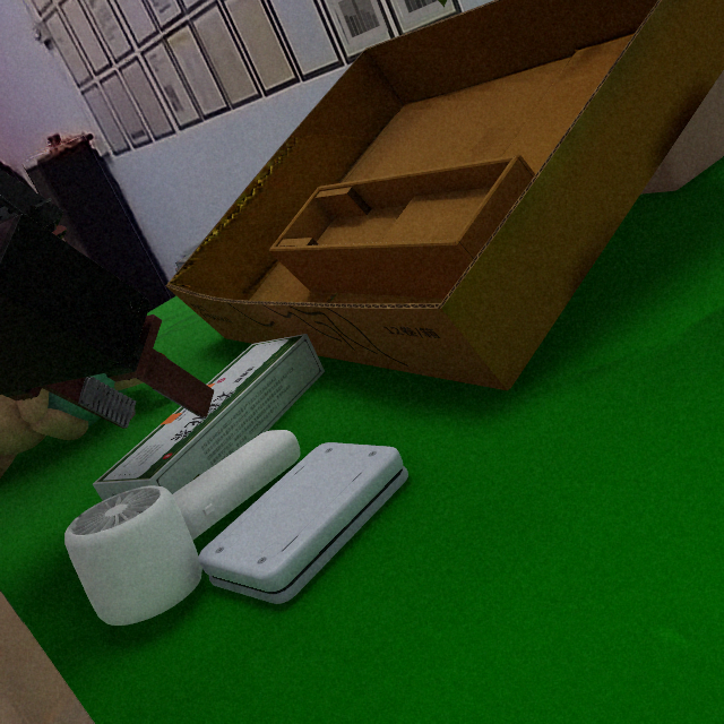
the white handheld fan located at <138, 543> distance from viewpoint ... 418 mm.
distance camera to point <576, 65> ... 717 mm.
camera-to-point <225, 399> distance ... 592 mm.
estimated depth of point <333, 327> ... 601 mm.
